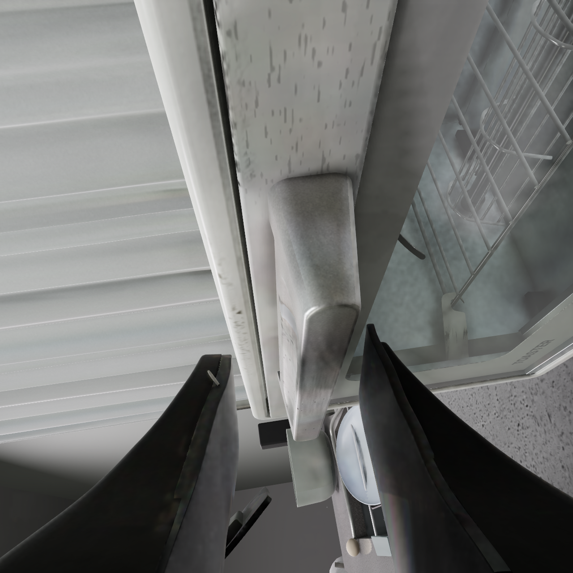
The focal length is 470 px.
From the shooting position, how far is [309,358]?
0.098m

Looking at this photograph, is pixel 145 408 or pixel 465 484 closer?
pixel 465 484

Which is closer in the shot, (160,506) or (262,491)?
(160,506)

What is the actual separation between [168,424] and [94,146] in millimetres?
629

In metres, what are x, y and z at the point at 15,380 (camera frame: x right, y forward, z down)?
(-0.755, 1.312, 0.263)

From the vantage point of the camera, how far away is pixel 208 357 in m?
0.110

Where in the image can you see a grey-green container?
(313, 460)

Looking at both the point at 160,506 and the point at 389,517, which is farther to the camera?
the point at 389,517

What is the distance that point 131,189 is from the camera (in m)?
0.720

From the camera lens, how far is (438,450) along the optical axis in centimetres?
7.4

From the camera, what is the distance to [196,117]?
0.074 m

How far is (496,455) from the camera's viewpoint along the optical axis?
7.2cm

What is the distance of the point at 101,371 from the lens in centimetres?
133.6

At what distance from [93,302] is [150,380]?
0.556m

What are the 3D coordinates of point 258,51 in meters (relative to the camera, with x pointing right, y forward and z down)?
(-0.004, 0.064, -0.032)

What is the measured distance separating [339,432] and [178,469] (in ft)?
3.813

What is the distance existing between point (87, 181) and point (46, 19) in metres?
0.236

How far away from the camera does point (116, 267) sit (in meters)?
0.869

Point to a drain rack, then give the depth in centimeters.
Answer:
[384,547], 93.9 centimeters
